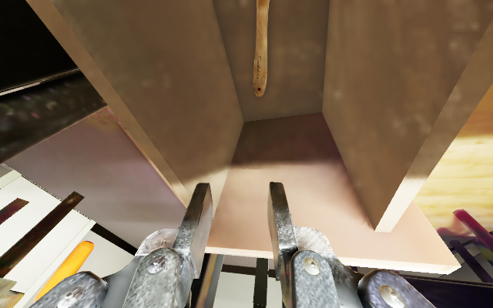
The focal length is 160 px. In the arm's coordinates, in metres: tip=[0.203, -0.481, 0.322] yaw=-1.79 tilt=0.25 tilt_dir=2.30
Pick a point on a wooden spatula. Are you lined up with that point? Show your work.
Wooden spatula: pixel (261, 38)
Going straight down, the gripper lands at: (265, 74)
Gap right in the picture ≈ -0.009 m
Gap up in the picture ≈ 0.051 m
Picture right, in the arm's axes = (cos(yaw), sin(yaw)) = (cos(-1.79), sin(-1.79)) = (-0.217, -0.976)
Picture up, in the arm's axes = (-sin(yaw), cos(yaw)) = (0.976, -0.217)
Move = gap right · picture right + gap up · picture up = -0.009 · (-0.217, -0.976) + 0.051 · (0.976, -0.217) = (0.052, -0.002) m
Target = tip + move = (0.203, -0.481) + (0.052, -0.002) = (0.255, -0.483) m
Length of the move = √(0.052² + (-0.002)²) = 0.052 m
Lined up (within 0.02 m)? 0.052 ≥ 0.02, so no
